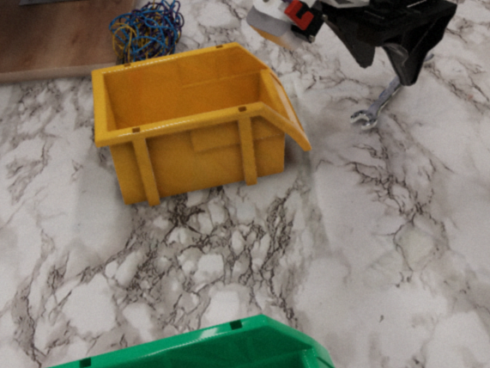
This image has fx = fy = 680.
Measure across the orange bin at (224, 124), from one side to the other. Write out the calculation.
Real size ≈ 13.3 cm
Opposite edges: (184, 52), (211, 187)
Size in pixels = √((211 - 184)² + (187 - 52)²) = 138 px
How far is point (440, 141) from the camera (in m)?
0.630
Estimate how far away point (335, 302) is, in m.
0.504
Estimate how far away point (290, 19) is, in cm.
47.9
